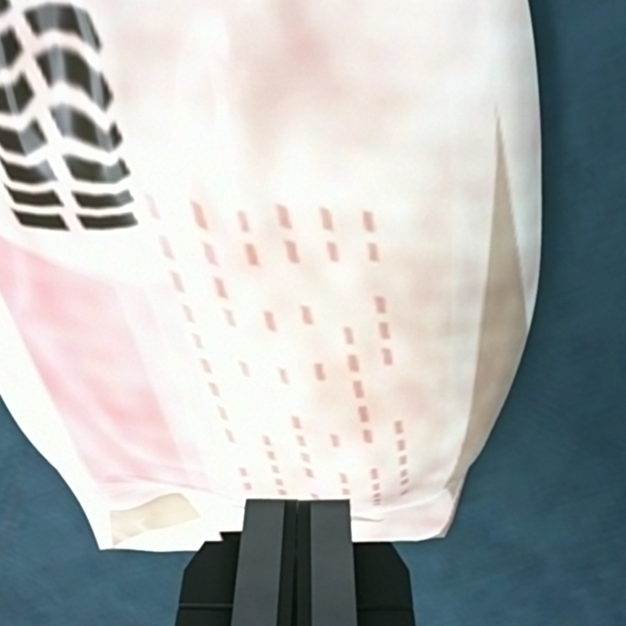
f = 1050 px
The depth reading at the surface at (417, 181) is 168mm.
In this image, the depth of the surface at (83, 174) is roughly 169mm.
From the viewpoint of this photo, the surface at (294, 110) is 163mm away.
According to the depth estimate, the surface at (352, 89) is 163mm from the camera.
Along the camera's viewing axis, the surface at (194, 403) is 197mm out.
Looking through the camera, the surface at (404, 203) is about 170mm away.
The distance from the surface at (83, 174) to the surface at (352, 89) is 45mm.
